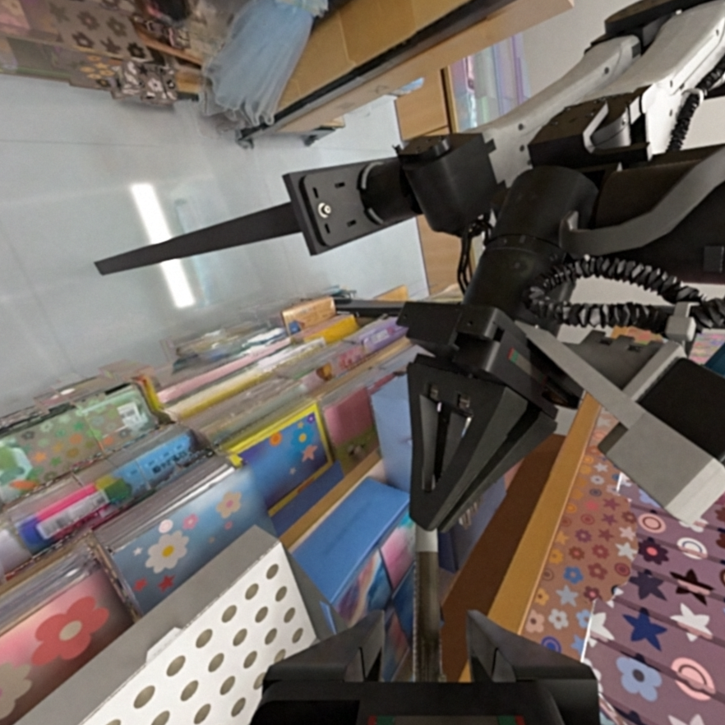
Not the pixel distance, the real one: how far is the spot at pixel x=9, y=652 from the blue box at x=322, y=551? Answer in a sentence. Measured in 3D, the distance from the spot at pixel x=9, y=652 to the blue box at x=322, y=551 is 29.3 centimetres.
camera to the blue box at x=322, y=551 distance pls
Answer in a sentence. The blue box at x=322, y=551 lies at roughly 39.4 centimetres from the camera.
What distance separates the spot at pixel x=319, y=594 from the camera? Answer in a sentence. The camera is separated from the spot at pixel x=319, y=594 by 34.2 centimetres.
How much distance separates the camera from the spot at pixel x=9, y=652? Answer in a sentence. The spot at pixel x=9, y=652 is at a depth of 42.6 centimetres.
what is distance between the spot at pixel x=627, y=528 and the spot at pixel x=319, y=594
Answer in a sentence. The direct distance between the spot at pixel x=627, y=528 and the spot at pixel x=319, y=594 works out to 27.2 centimetres.
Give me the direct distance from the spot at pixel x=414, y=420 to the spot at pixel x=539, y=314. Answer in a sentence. Measured point to point, the spot at pixel x=414, y=420 and the spot at pixel x=539, y=314 are 8.7 centimetres apart.
